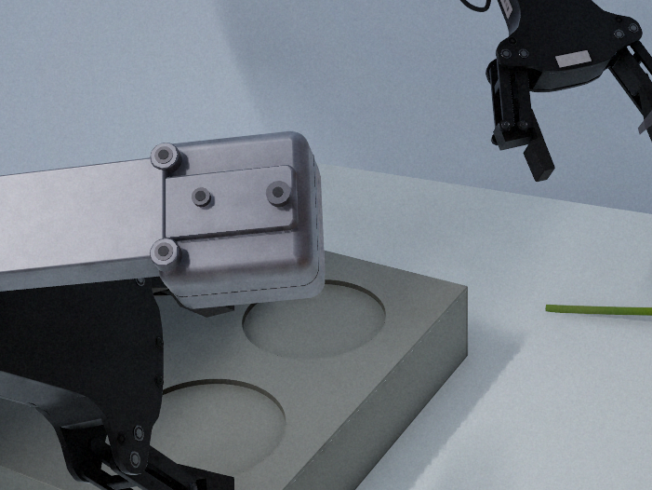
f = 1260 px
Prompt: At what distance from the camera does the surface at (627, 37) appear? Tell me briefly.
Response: Looks like 71.6cm.

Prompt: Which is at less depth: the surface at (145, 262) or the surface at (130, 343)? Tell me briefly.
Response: It's the surface at (145, 262).

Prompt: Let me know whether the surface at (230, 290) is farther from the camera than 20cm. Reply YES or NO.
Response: YES

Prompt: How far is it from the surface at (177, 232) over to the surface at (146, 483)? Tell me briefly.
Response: I'd say 15.7cm.

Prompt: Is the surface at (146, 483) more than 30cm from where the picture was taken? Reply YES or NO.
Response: YES

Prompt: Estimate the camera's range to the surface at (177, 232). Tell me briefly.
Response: Looks like 34.4cm.

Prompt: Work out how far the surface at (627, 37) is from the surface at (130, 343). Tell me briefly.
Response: That's roughly 37.9cm.

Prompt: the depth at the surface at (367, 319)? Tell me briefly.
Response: Depth: 69.2cm.

